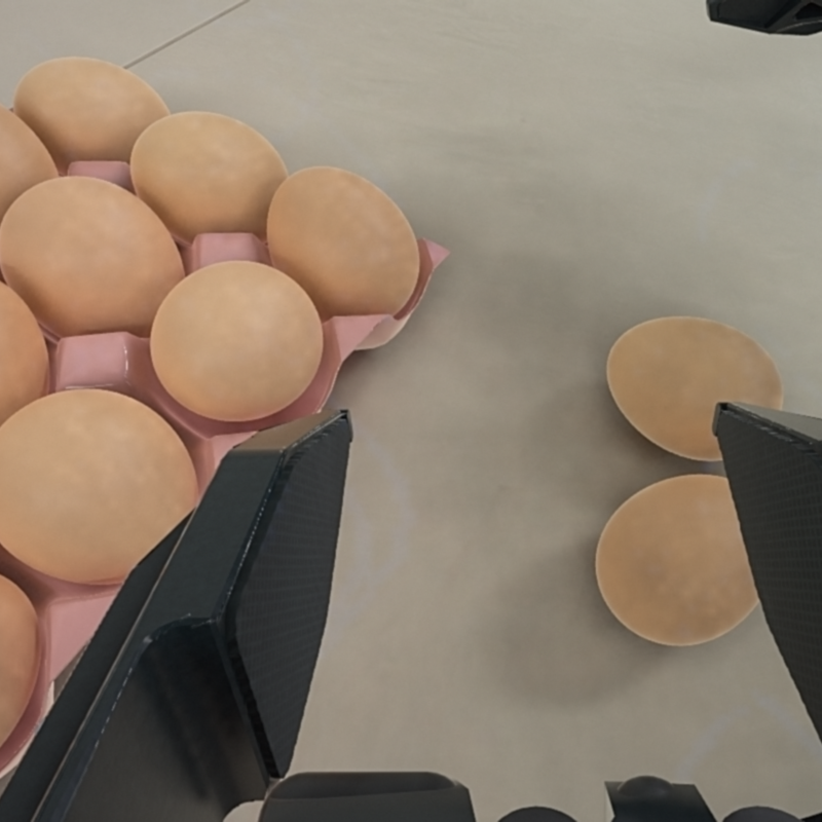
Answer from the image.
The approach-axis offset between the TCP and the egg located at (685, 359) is 0.085 m.
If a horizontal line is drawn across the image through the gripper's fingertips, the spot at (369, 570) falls below it.
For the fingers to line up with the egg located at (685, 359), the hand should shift 0.052 m to the right.
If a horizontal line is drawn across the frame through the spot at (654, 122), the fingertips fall below it.
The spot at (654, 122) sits 0.264 m from the gripper's fingertips.
